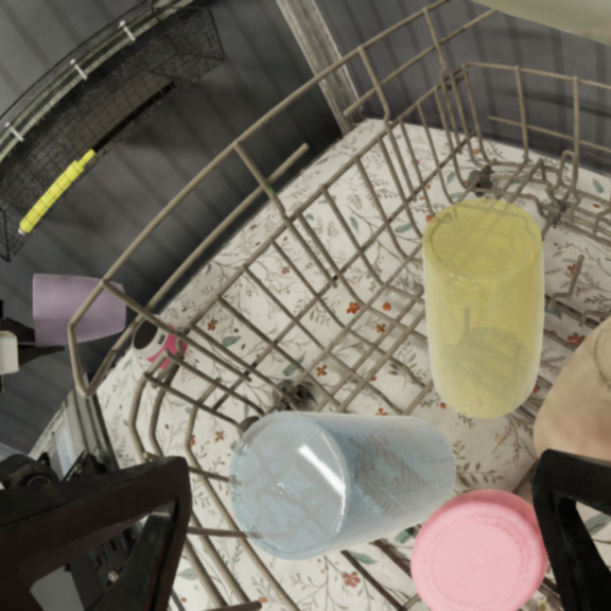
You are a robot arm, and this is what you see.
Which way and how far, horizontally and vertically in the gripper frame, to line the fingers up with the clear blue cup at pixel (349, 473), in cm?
left 0.3 centimeters; down 2.6 centimeters
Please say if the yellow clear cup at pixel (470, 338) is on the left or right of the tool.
right
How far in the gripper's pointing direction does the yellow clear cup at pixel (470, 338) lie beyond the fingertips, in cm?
around 10.2 centimeters
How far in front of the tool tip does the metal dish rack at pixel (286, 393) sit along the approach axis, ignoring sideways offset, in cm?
around 24.4 centimeters
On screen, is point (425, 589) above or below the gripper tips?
below
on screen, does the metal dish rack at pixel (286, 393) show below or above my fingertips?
above
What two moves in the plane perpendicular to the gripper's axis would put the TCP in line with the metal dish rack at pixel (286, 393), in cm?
left 5.6 centimeters; down 8.3 centimeters
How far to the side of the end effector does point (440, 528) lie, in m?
right 0.037 meters
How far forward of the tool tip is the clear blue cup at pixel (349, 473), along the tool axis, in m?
around 0.042 meters
